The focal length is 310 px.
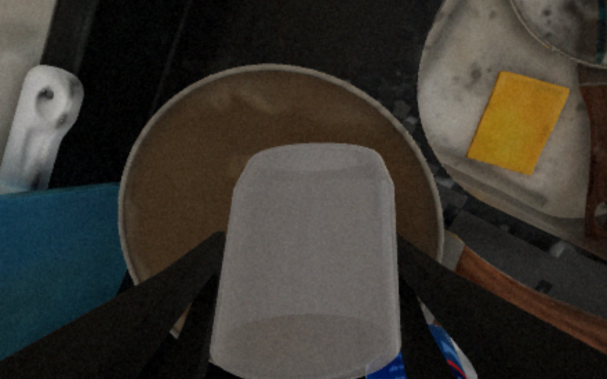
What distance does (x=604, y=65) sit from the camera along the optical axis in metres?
0.304

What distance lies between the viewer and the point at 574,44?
30.3cm

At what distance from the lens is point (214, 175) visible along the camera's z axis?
0.163 m

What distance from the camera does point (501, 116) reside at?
13.58 inches

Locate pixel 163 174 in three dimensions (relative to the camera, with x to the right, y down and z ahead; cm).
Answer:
(-7.5, -0.9, 16.8)

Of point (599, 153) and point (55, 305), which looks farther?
point (599, 153)

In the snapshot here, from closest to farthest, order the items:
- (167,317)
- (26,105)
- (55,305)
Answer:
(167,317), (26,105), (55,305)

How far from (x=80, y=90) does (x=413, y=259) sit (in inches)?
7.65

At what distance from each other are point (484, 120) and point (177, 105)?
338 mm

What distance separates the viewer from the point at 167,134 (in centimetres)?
16.3

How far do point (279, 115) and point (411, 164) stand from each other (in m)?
0.069

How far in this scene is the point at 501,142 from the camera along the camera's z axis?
0.351m

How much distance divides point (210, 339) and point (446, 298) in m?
0.074

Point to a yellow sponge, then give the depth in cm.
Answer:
(516, 132), 34.6 cm

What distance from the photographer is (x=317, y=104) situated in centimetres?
14.6

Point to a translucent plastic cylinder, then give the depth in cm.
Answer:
(315,197), 8.5 cm

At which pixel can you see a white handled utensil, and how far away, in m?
[47,99], 0.173 m

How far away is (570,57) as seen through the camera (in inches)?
11.88

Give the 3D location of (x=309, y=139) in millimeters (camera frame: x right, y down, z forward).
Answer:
(3, -25, 151)
